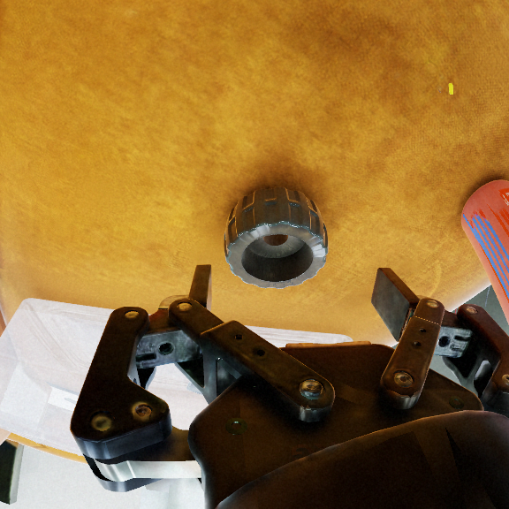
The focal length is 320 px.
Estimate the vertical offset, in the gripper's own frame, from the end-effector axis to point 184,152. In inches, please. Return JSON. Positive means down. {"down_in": -2.5}
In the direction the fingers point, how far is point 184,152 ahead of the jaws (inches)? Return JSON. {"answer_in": 0.7}
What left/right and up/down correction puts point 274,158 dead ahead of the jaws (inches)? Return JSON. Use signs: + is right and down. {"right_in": -0.3, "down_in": -2.3}
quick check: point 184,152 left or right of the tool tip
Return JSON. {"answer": "left"}
